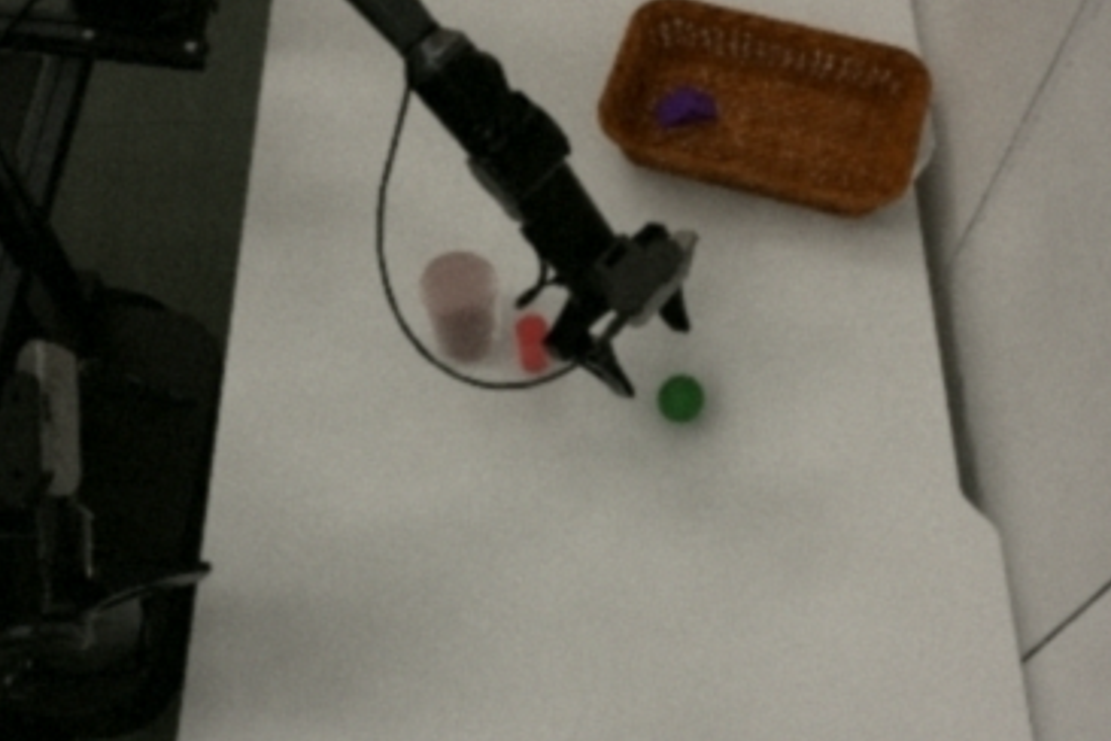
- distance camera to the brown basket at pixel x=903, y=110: 1.3 metres.
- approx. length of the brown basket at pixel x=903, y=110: 0.3 metres.
